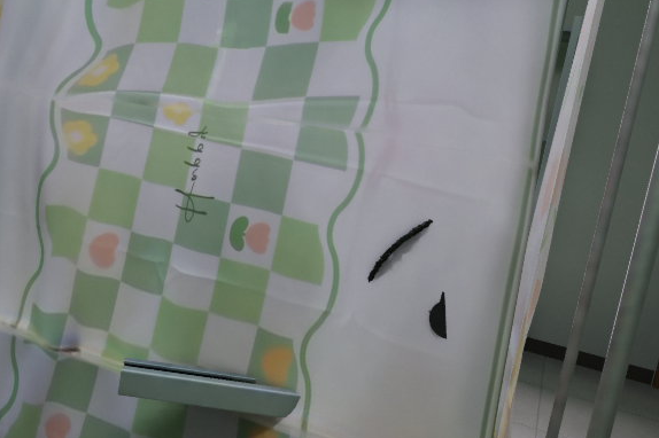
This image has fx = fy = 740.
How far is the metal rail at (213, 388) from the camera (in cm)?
113.1
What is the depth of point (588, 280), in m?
1.587
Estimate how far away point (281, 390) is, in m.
1.143
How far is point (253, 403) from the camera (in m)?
1.138
